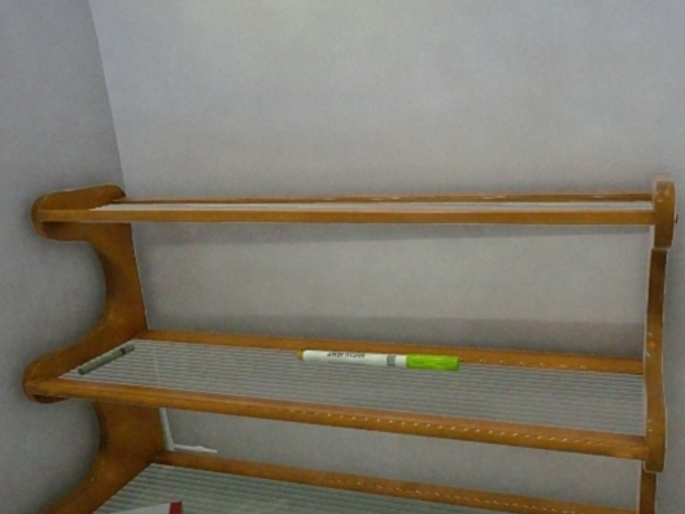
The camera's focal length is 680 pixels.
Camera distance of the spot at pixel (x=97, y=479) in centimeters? 64.8cm.
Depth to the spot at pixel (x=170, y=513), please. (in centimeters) 60.8cm.
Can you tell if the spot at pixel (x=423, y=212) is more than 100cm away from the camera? No.
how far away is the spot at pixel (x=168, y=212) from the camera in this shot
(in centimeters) 53.7cm.
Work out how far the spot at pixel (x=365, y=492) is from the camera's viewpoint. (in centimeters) 62.2cm.
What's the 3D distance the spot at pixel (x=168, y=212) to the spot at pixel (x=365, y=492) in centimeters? 30.8cm.
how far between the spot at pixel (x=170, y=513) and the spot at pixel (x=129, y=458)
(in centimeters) 10.2cm.
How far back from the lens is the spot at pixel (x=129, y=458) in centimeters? 68.6cm.
